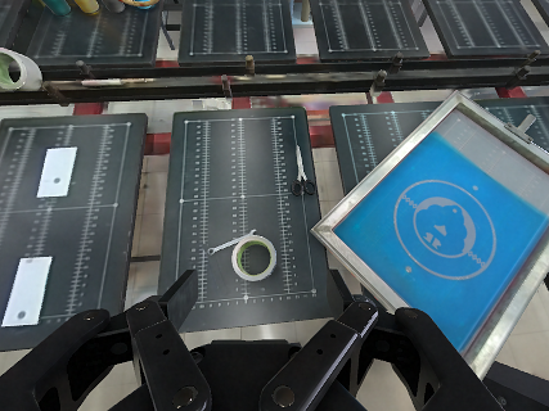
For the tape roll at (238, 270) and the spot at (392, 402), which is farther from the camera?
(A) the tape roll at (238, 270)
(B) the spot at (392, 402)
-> (B)
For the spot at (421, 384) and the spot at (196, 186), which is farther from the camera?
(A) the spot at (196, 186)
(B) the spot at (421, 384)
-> (A)
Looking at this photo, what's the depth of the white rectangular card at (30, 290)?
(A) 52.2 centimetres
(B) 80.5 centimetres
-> (A)
